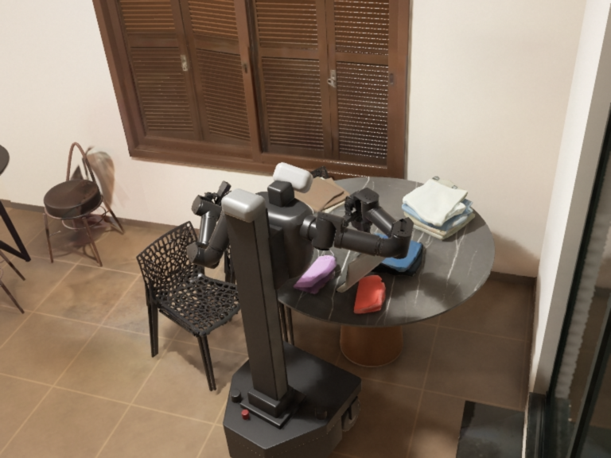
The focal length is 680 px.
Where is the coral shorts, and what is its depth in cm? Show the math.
Pixel: (366, 294)
Endpoints: (356, 294), (385, 294)
Size in the image = 385 - 356 = 29 px
True size: about 13.8 cm
Depth = focal length * true size / size in the image = 680 * 13.8 / 29 = 323.6 cm
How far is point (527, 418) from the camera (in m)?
3.08
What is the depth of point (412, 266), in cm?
329.2
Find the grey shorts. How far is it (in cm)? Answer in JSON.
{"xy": [363, 266], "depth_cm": 310.9}
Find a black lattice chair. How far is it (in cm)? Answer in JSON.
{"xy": [204, 333], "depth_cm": 350.5}
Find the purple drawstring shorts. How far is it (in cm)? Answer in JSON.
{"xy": [321, 271], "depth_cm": 327.8}
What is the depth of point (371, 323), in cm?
304.6
